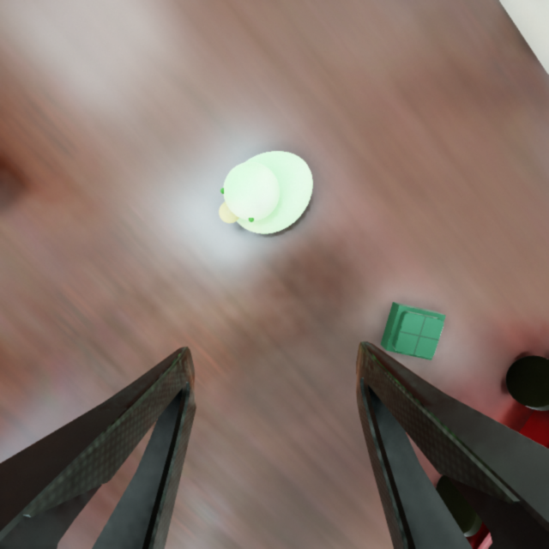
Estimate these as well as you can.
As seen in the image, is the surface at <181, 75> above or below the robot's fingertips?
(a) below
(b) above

b

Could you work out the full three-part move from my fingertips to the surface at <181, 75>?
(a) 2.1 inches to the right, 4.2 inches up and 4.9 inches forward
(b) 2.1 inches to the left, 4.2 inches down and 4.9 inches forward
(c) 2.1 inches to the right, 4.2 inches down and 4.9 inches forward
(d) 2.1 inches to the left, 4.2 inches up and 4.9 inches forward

d

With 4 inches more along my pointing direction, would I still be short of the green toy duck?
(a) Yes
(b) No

b

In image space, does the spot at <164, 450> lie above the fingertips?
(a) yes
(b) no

b

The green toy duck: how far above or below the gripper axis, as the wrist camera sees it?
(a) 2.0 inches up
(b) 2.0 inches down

a

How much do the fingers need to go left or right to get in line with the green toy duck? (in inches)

0.3 inches to the left.

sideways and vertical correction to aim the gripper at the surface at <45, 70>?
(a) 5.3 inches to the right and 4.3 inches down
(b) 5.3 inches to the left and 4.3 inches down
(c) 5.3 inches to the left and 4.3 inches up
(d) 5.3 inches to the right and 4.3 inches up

c

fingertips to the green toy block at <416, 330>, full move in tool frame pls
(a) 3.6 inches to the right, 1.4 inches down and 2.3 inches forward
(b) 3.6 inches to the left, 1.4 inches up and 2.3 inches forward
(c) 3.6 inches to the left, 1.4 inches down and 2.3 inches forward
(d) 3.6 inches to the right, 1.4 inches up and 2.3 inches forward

a

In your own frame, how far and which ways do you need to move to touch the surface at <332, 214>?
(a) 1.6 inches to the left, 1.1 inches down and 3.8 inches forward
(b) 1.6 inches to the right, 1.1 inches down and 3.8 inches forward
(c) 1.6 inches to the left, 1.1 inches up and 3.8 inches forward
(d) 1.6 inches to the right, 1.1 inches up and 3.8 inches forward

d

